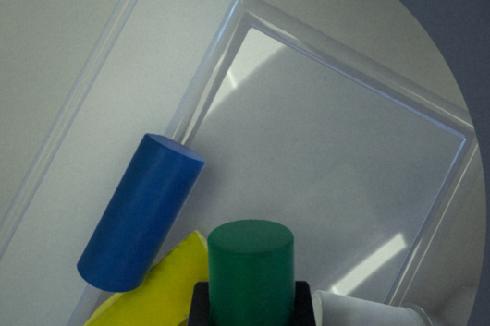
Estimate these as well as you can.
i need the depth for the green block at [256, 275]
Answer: 8 centimeters
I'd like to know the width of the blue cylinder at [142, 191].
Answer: 3 centimeters
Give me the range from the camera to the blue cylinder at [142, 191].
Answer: 11 centimeters
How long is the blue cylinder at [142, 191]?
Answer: 6 centimeters
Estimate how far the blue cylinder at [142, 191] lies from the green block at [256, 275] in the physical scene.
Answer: 5 centimeters
